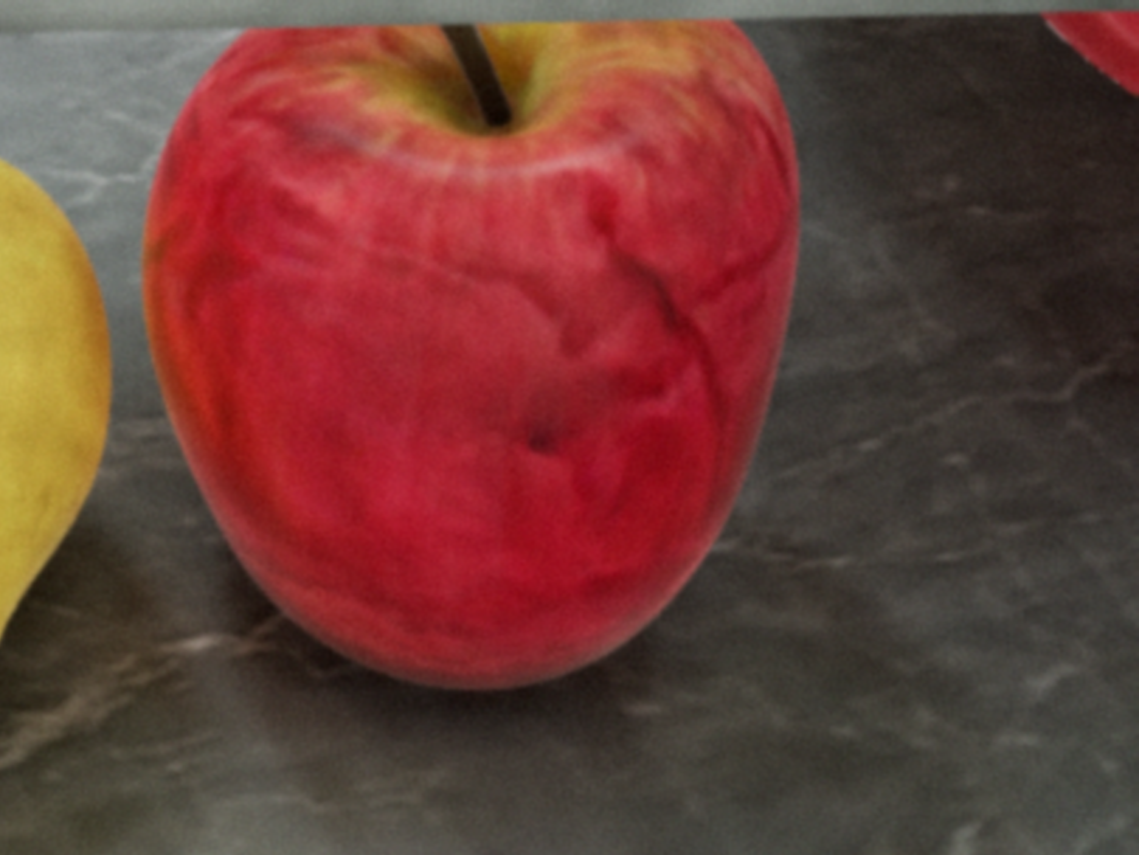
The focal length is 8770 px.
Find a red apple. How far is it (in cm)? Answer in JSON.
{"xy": [535, 347], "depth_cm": 90.3}
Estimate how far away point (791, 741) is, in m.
0.949
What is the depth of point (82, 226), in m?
0.992
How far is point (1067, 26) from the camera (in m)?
0.953
